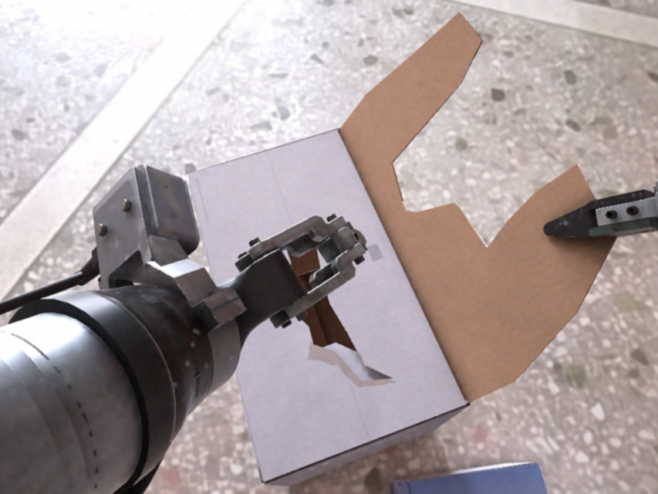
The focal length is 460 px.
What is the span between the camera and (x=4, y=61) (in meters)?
0.746

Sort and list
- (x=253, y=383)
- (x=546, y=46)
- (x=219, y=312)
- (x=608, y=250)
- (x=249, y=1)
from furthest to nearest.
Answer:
(x=249, y=1), (x=546, y=46), (x=253, y=383), (x=608, y=250), (x=219, y=312)

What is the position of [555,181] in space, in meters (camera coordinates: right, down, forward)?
(0.142, -0.041, 0.290)

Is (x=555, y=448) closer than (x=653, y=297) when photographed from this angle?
Yes

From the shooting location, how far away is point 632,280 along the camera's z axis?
0.554 metres

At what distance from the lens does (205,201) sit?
42.1cm

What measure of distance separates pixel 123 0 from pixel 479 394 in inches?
34.69

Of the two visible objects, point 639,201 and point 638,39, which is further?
point 638,39

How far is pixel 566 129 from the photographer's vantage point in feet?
2.198

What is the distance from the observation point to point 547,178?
62.7 centimetres

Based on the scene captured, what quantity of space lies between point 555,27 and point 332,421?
769mm

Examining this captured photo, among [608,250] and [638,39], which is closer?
[608,250]

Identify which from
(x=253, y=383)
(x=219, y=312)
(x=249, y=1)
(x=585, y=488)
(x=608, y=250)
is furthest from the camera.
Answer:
(x=249, y=1)

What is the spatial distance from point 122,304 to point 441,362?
0.257 m

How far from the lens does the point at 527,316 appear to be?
302 mm

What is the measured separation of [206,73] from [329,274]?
60.7 cm

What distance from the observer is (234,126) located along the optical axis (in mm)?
675

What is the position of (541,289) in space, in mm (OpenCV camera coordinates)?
(135, 27, 295)

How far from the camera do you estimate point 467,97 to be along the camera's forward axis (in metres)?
0.702

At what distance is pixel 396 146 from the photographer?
397mm

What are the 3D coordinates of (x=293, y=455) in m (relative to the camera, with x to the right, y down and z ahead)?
(-0.025, 0.145, 0.318)

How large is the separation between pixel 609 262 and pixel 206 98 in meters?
0.600

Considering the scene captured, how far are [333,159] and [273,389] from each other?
0.218 metres
